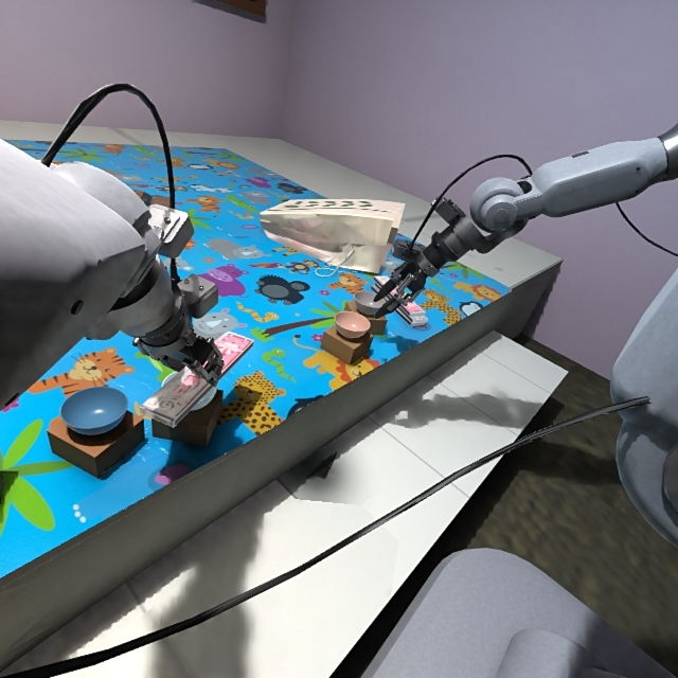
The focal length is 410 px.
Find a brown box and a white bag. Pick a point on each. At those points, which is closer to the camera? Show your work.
Brown box: at (363, 342), depth ≈ 87.2 cm
White bag: at (346, 228), depth ≈ 129.6 cm
Depths: 87.2 < 129.6
Closer: brown box
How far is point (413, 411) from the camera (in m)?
1.139
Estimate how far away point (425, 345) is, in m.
1.130
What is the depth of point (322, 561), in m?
0.741
